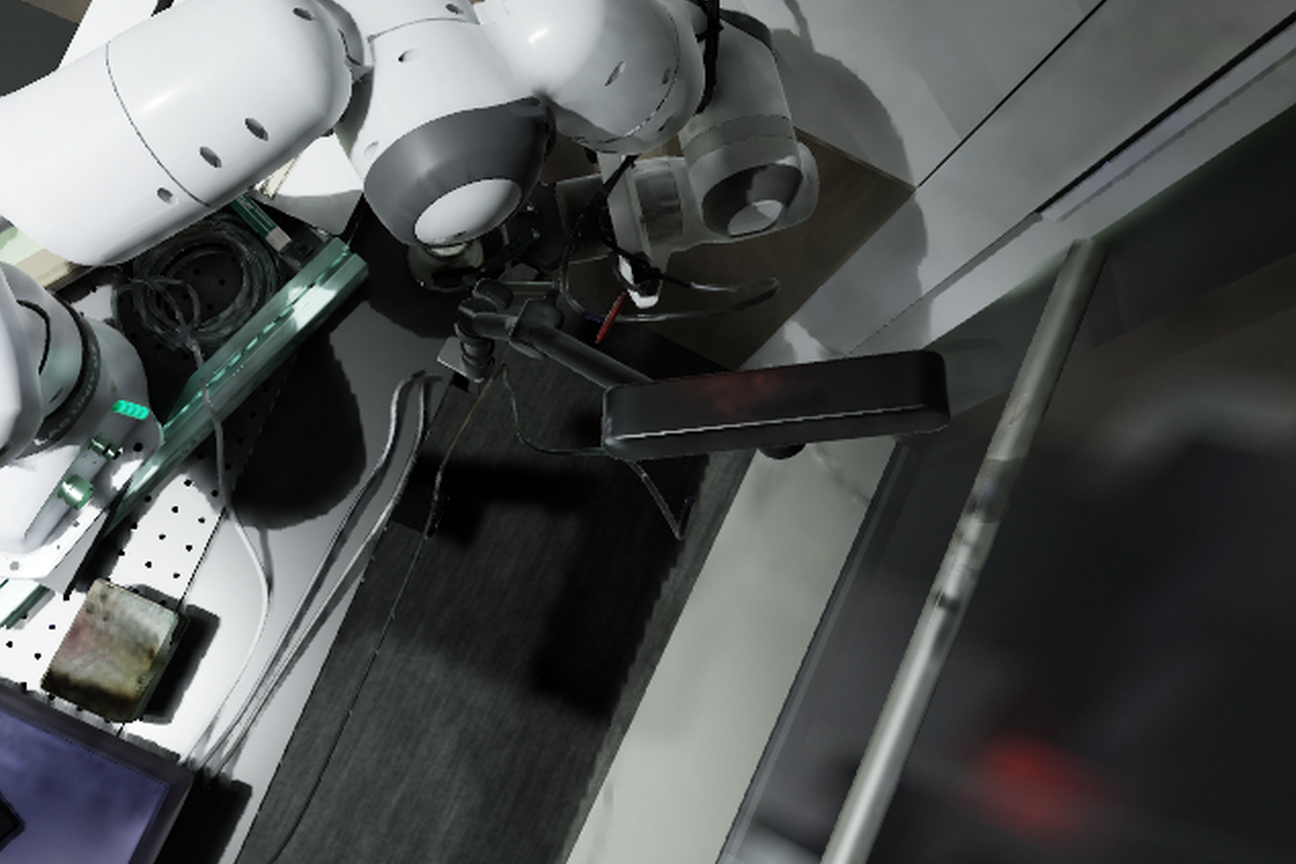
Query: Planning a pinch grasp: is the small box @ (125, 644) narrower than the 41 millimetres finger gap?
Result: No.
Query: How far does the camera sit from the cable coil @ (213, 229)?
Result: 1179 millimetres or so.
